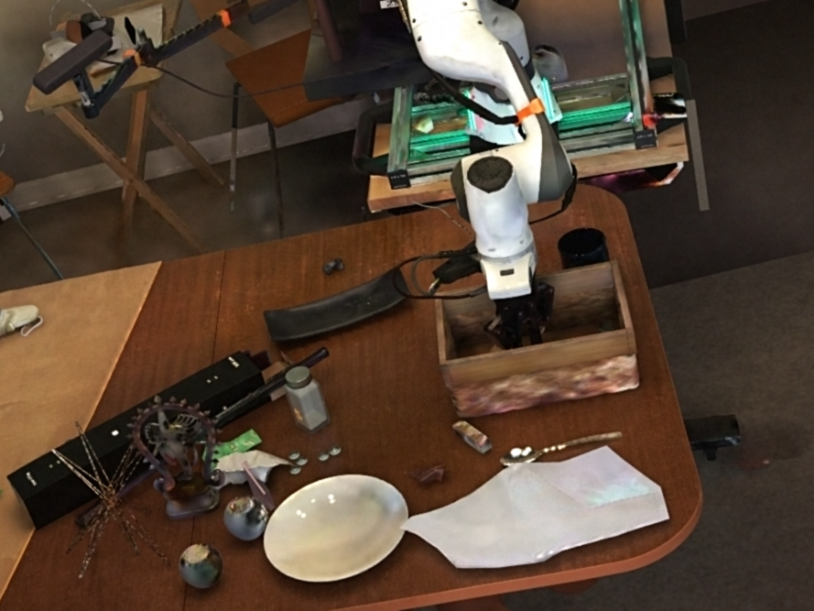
1. For a two-finger grasp, how wide is the white plate? Report lengths in feet. Use a full sentence.
The white plate is approximately 0.7 ft in width.
2. Along the viewing direction, how far away is the dark ring statue? Report lengths in feet. Use a full sentence.
The depth at the dark ring statue is 8.3 ft.
3. Estimate how far from the lens the wire star ornament is. Report lengths in feet. Use a full sentence.
Relative to the camera, the wire star ornament sits at a depth of 8.0 ft.
4. How much distance separates the camera from the white plate? Report lengths in feet. Use a full sentence.
The distance from the camera to the white plate comes out to 8.0 ft.
